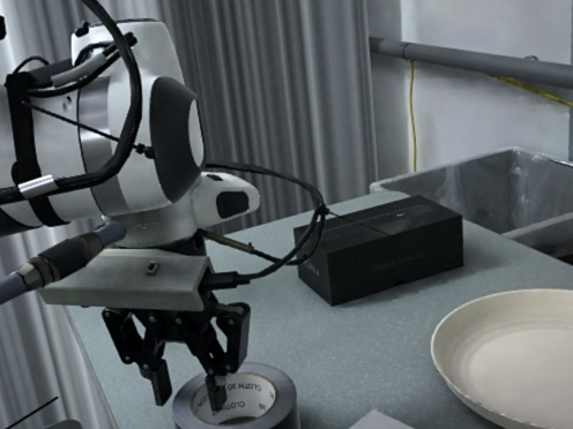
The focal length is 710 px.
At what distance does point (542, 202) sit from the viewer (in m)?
1.457

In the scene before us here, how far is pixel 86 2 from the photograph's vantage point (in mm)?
372

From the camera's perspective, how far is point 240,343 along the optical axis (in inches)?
24.18

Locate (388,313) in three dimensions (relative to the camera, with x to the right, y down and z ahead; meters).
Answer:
(0.124, 0.120, 0.876)

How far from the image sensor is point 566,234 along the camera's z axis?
1.149m

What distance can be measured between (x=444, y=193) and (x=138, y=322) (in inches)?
30.14

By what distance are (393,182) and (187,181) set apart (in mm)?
963

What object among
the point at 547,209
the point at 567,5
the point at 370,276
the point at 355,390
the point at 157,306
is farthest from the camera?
the point at 547,209

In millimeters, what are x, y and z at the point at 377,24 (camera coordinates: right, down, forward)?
(254, -534, 1981)

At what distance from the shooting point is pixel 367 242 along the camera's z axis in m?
0.896

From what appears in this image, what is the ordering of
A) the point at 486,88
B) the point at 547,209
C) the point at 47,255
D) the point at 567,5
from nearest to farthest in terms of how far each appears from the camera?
the point at 47,255
the point at 567,5
the point at 547,209
the point at 486,88

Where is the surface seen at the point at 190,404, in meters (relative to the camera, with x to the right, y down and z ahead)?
(-0.090, 0.176, 0.657)

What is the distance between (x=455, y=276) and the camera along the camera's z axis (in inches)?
37.33

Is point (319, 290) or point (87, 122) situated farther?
point (319, 290)

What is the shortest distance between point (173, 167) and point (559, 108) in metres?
1.123

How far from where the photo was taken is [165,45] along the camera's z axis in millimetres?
531

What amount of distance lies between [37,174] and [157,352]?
27.7 cm

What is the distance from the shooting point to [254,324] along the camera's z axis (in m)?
0.881

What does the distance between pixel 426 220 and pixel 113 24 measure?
25.13 inches

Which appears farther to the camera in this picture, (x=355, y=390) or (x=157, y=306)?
(x=355, y=390)

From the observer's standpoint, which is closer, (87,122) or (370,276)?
(87,122)

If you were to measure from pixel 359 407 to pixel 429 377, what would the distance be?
86mm

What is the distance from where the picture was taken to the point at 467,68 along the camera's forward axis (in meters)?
1.504
